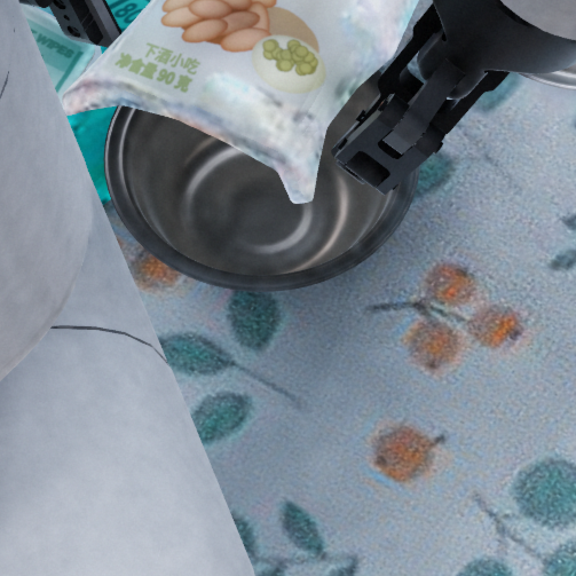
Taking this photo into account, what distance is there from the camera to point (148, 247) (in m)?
1.091

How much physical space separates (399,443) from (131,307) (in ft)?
1.374

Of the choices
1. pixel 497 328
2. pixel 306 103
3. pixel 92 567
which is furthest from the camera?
pixel 497 328

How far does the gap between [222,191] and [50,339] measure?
1.641 ft

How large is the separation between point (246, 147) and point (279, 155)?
0.047 ft

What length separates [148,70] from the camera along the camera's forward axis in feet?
3.507

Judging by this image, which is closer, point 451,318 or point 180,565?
point 180,565

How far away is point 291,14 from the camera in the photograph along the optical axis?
1.065 metres

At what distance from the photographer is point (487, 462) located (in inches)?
43.02

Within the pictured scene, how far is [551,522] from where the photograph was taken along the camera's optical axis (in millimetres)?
1079

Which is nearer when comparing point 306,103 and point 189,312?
point 306,103

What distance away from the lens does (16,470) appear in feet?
2.089

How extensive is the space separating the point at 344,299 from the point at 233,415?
0.239ft

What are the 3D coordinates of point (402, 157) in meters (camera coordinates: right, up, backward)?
(0.042, 0.048, -0.984)

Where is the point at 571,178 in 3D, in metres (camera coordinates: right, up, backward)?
(0.125, 0.048, -1.164)

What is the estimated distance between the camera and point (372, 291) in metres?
1.134

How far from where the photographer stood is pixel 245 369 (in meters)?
1.114
